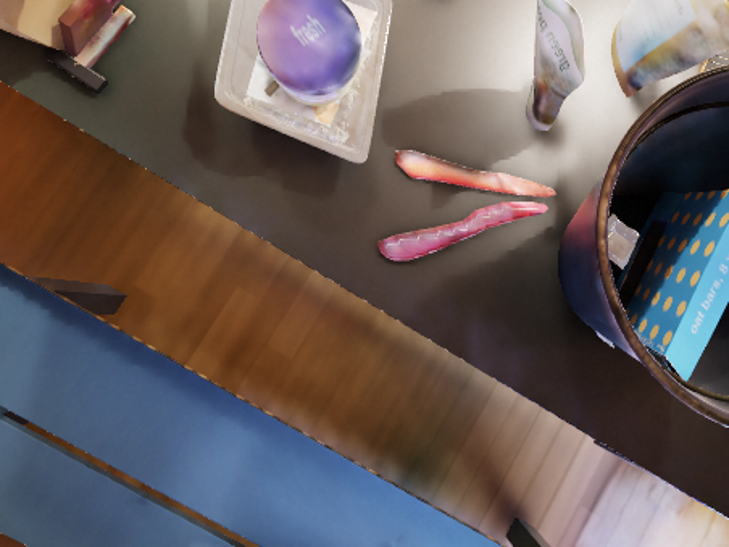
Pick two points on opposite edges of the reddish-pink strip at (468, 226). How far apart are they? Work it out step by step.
Physical span ≈ 18.2 cm
Edges: (383, 253), (541, 204)
Span in the image = √((541 - 383)² + (253 - 204)²) = 165 px
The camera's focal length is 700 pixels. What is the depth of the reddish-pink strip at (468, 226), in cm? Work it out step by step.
Depth = focal length × physical span / span in the image = 700 × 18.2 / 165 = 77.2 cm
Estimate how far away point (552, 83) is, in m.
0.691
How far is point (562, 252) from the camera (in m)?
0.735
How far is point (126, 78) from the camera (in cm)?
72.0
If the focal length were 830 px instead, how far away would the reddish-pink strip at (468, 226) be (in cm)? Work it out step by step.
Depth = focal length × physical span / span in the image = 830 × 18.2 / 165 = 91.6 cm
